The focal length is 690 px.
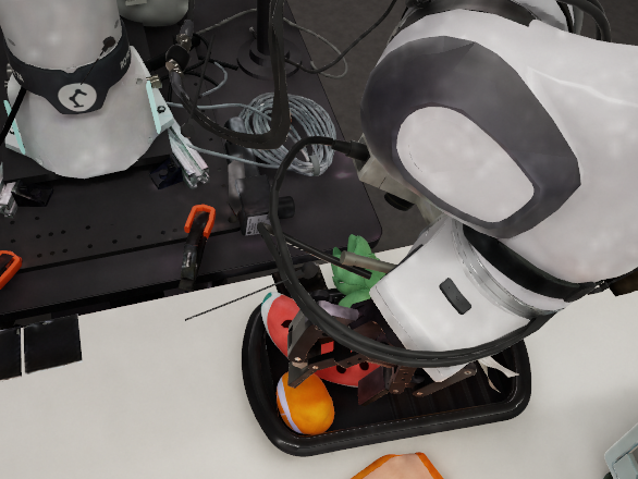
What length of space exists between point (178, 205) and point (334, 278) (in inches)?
9.09

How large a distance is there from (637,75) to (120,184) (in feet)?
2.021

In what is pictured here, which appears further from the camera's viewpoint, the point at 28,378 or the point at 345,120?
the point at 345,120

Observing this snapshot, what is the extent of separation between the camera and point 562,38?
318mm

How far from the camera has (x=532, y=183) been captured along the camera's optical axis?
1.028 feet

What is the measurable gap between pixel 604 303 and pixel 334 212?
1.006ft

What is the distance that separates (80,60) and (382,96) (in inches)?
17.09

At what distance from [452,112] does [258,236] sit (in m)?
0.493

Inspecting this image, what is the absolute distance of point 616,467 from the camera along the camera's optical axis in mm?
553

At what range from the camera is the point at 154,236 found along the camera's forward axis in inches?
29.81

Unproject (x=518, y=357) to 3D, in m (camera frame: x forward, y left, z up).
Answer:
(0.624, -0.180, -0.106)

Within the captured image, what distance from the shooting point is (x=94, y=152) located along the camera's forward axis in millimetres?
744

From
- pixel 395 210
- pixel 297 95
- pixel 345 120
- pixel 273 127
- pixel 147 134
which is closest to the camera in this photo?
pixel 273 127

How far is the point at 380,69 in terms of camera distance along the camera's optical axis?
0.326 meters

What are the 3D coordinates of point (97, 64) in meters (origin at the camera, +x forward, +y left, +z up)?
(0.669, 0.214, 0.169)

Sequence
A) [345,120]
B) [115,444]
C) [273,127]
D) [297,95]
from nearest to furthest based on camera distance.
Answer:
[273,127]
[115,444]
[297,95]
[345,120]

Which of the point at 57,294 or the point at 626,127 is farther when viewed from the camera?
the point at 57,294

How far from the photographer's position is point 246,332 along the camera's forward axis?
2.046 ft

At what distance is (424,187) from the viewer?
1.101 ft

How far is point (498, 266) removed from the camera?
0.369 m

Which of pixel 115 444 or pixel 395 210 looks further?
pixel 395 210

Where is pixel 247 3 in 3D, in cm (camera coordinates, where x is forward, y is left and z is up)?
(103.1, 10.6, 35.1)

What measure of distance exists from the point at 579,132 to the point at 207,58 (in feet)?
0.895
